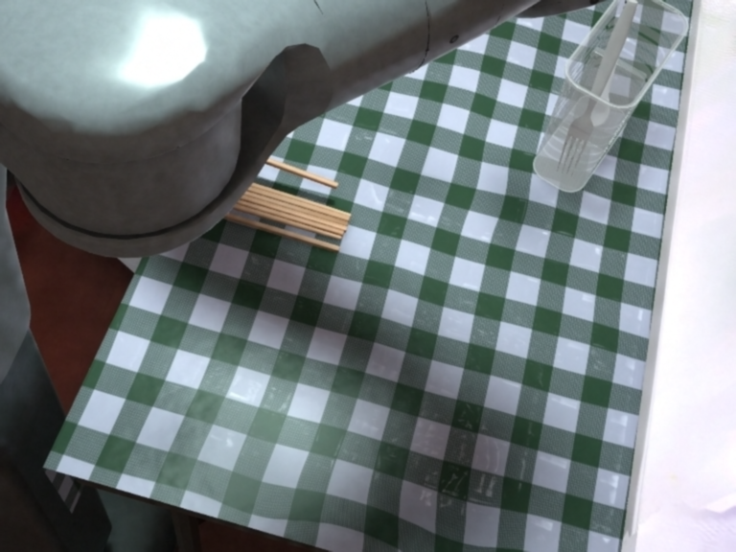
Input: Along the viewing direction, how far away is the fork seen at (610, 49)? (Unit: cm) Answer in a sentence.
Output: It's roughly 98.3 cm from the lens.
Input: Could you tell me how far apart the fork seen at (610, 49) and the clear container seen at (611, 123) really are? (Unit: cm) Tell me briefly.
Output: Around 7.7 cm, point to point.
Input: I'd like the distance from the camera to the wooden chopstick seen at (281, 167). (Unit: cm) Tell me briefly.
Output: 101.5 cm or so.
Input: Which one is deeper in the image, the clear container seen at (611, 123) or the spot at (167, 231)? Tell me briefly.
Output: Looks like the clear container seen at (611, 123).
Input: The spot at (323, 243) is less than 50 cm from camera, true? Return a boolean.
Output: False
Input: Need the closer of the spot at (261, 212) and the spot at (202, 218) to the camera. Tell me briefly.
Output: The spot at (202, 218), by the look of it.
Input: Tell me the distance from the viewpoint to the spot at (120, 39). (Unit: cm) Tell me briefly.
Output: About 40.6 cm.
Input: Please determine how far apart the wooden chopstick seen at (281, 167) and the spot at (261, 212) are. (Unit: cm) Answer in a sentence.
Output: They're about 5.0 cm apart.
